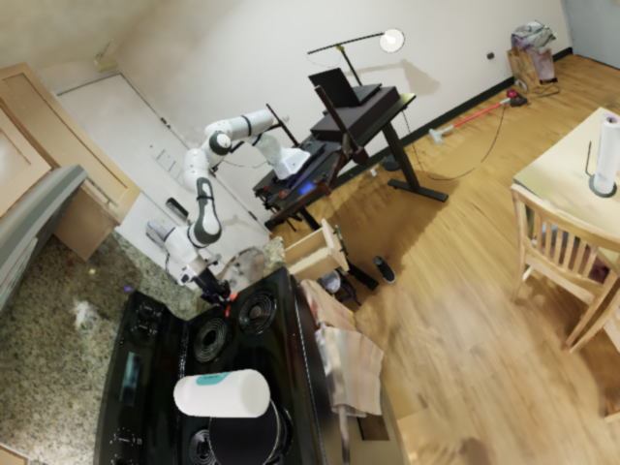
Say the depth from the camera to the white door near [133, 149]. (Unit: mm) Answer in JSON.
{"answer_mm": 1533}

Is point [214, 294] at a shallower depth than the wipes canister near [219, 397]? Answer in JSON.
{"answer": false}

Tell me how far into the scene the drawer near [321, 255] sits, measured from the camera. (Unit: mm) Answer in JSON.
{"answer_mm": 1232}

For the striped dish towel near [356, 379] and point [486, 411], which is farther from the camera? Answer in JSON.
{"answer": "point [486, 411]"}

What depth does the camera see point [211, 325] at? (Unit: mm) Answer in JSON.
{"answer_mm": 1030}

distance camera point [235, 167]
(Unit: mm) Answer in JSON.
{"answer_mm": 2563}

